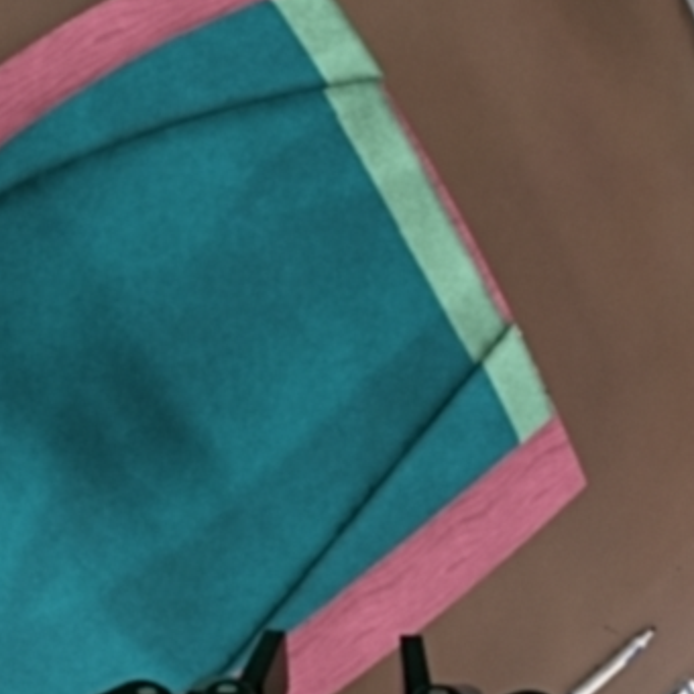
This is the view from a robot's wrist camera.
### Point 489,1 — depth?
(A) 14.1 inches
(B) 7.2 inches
(A) 14.1 inches

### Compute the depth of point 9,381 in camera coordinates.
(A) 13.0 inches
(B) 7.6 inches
(B) 7.6 inches

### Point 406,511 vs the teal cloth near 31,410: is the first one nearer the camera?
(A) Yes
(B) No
(B) No

